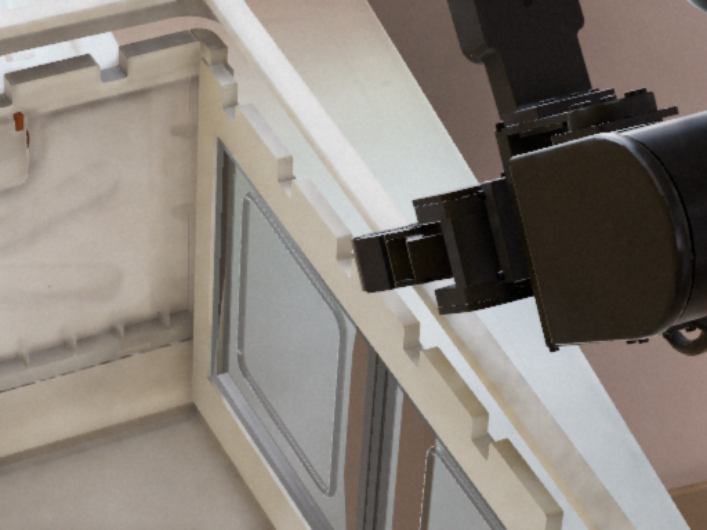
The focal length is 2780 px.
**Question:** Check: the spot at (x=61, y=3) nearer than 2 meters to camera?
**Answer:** yes

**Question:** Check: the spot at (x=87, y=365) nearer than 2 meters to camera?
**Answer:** yes

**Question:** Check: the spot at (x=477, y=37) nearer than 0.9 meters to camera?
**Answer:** no

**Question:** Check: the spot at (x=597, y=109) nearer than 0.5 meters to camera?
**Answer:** no

